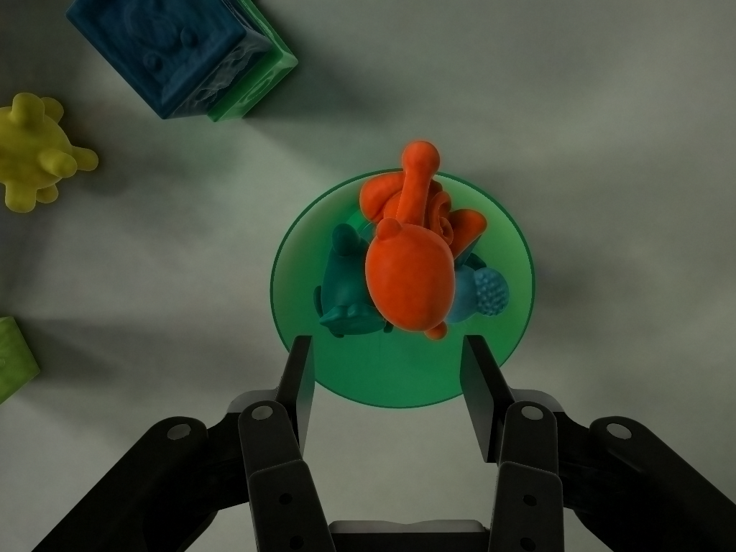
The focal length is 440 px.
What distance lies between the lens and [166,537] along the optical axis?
0.102m

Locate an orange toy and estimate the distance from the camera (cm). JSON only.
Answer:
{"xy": [415, 241], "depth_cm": 18.1}

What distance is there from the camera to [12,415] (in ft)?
1.286

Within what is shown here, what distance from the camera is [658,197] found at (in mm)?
311

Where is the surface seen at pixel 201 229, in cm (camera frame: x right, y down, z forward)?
(-12.3, -3.4, 32.5)

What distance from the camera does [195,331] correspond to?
35.7 cm

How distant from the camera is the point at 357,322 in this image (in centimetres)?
27.0

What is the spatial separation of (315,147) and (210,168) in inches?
2.95

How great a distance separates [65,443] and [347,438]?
0.260 metres

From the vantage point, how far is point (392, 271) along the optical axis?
0.580 feet

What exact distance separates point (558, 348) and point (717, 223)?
0.470 feet

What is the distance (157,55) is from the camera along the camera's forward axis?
18.6 centimetres

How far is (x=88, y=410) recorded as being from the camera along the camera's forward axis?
15.30 inches

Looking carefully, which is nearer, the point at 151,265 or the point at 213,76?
the point at 213,76

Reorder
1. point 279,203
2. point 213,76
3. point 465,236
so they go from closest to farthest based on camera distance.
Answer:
point 213,76
point 465,236
point 279,203

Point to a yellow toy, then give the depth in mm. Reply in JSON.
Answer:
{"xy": [35, 121], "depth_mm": 256}

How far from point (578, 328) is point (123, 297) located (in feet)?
1.189

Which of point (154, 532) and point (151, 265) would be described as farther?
point (151, 265)

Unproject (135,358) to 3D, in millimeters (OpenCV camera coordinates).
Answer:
(-194, 69, 368)
